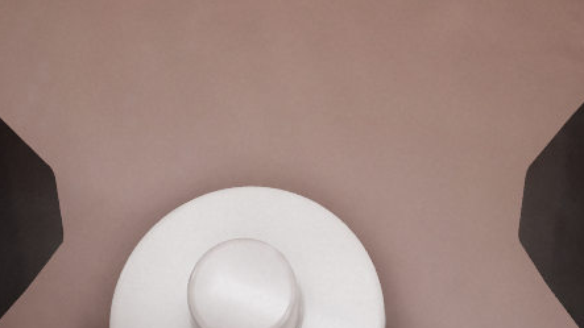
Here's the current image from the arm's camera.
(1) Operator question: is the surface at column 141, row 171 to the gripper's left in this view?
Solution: yep
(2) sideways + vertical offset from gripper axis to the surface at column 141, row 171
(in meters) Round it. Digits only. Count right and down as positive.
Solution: -0.04, 0.02
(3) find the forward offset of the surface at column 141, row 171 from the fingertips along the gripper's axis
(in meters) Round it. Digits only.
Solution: 0.06
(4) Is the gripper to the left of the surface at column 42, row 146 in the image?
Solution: nope
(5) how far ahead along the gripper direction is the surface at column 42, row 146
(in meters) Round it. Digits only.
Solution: 0.07
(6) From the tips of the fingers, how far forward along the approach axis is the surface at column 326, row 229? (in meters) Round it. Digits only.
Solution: 0.05
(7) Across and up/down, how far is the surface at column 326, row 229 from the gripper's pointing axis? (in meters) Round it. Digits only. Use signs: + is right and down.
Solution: 0.01, 0.03
